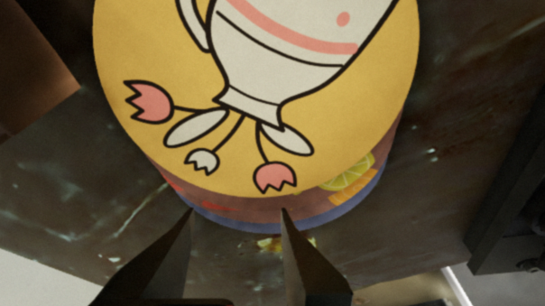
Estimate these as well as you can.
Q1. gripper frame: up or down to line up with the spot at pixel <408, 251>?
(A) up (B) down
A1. (B) down

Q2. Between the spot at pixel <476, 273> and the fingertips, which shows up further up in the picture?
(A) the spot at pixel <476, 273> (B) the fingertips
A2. (B) the fingertips

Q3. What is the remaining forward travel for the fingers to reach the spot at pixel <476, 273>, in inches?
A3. 0.8 in.

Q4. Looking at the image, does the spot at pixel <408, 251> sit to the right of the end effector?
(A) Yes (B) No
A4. (A) Yes

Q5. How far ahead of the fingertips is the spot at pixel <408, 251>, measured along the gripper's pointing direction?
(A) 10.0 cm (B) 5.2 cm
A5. (B) 5.2 cm

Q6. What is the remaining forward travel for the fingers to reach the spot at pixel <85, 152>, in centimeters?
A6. 0.8 cm.

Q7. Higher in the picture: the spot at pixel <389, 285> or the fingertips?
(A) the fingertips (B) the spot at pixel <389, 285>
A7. (A) the fingertips

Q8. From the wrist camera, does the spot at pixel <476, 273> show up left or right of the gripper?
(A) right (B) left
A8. (A) right

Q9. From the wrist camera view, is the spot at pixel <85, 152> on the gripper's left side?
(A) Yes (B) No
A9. (A) Yes

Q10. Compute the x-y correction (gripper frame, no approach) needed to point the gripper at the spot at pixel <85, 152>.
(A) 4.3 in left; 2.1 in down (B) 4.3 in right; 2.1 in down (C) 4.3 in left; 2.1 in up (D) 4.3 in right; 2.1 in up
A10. (C) 4.3 in left; 2.1 in up

